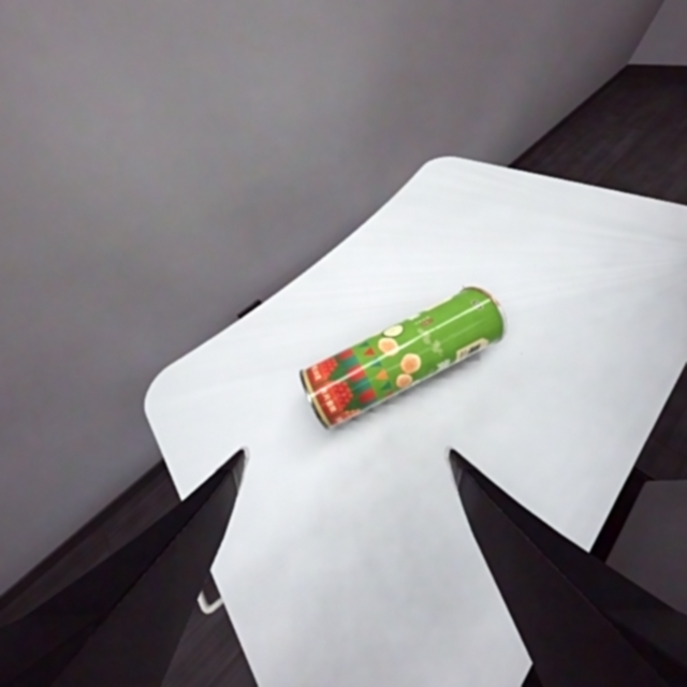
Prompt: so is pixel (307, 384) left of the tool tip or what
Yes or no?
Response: Yes.

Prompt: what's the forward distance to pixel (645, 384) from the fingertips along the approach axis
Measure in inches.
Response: Looks like 4.6 inches.

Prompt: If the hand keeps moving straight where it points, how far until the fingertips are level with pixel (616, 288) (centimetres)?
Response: That'd be 20.6 centimetres.

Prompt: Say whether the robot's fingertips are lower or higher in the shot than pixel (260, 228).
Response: The robot's fingertips are lower in the shot.

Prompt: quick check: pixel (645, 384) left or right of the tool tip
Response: Easy: right.

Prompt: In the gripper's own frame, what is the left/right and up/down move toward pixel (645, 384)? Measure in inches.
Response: It's 11.6 inches right and 1.3 inches down.

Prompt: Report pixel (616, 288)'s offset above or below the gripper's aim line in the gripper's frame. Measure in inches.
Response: You'd move 1.9 inches up.

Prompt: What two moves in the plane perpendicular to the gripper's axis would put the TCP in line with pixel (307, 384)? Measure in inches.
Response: Shift 1.4 inches left and 1.1 inches down.

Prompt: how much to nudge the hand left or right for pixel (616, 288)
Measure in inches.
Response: Something like 12.9 inches right.

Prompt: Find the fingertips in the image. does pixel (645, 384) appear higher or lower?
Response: Pixel (645, 384) is higher in the image.

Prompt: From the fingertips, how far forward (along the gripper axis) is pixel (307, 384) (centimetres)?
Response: About 10.7 centimetres.

